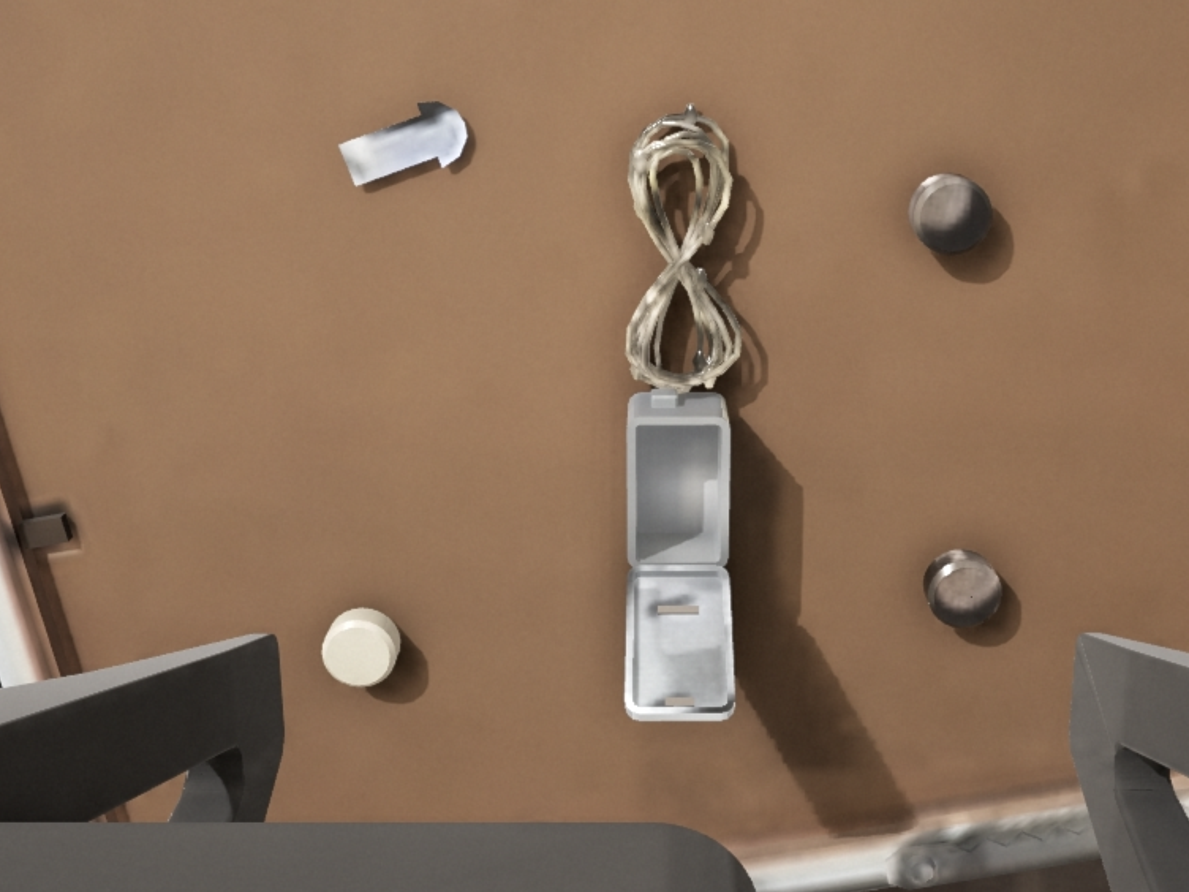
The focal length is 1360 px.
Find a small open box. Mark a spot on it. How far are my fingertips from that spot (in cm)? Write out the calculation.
Where the fingertips would meet: pixel (676, 687), depth ≈ 15.4 cm
Small open box: pixel (666, 623), depth ≈ 19.7 cm
Ahead = object depth − fingertip depth = 19.7 − 15.4 = 4.3 cm
Right of the fingertips ≈ -0.1 cm
Down from the fingertips ≈ 0.3 cm
Distance = √(ahead² + right² + down²) = √(4.3² + (-0.1)² + 0.3²) = 4.3 cm
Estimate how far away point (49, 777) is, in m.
0.10
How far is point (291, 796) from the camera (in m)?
0.23
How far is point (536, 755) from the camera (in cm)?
22.5
